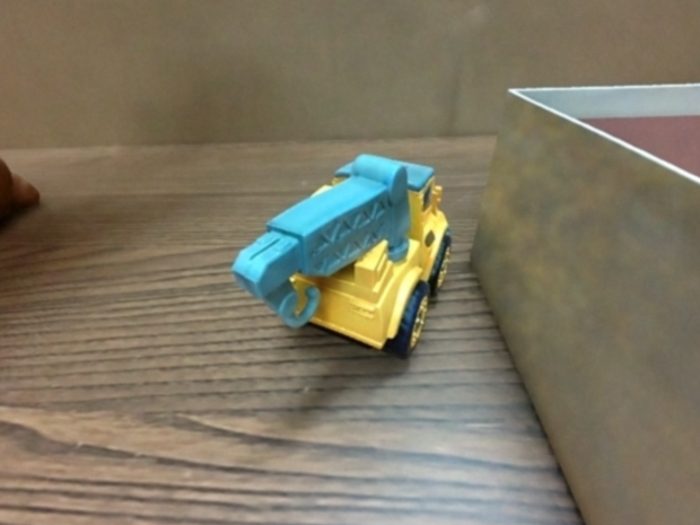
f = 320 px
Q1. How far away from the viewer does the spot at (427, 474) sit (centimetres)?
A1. I'd estimate 10.3 centimeters.

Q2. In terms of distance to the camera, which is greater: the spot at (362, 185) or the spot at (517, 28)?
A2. I'd go with the spot at (517, 28).

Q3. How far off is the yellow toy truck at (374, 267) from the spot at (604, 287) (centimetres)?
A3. My estimate is 6.0 centimeters.

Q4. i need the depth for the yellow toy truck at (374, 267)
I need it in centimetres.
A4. Estimated at 9.9 centimeters.

